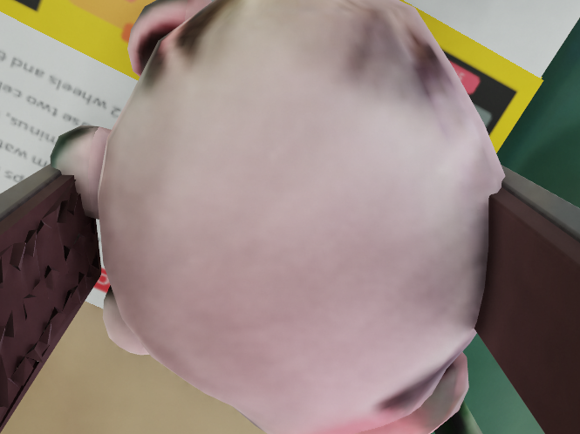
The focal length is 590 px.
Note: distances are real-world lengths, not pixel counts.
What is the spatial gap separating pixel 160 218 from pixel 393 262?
29mm

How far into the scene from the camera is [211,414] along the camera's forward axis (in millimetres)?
164

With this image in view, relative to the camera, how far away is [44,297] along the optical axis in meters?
0.072

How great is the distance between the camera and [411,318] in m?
0.073

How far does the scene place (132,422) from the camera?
0.165 meters

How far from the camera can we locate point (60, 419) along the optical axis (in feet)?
0.540

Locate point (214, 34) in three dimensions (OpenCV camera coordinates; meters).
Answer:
(-0.009, -0.023, 0.073)

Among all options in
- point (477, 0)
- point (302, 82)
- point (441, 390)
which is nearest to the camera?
point (302, 82)

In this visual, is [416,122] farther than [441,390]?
No

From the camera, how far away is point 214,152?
0.235 ft

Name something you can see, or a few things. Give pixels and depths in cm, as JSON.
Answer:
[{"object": "pink plush toy", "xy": [307, 181], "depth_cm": 6.9}]

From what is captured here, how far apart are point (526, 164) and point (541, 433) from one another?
93mm

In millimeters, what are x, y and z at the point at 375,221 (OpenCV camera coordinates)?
(10, 1, 70)

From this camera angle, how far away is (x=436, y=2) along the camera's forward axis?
12.8 cm

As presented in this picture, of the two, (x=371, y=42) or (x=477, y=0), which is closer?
(x=371, y=42)

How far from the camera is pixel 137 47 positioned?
85 mm

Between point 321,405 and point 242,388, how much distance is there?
1.1 centimetres

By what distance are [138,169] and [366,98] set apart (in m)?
0.030
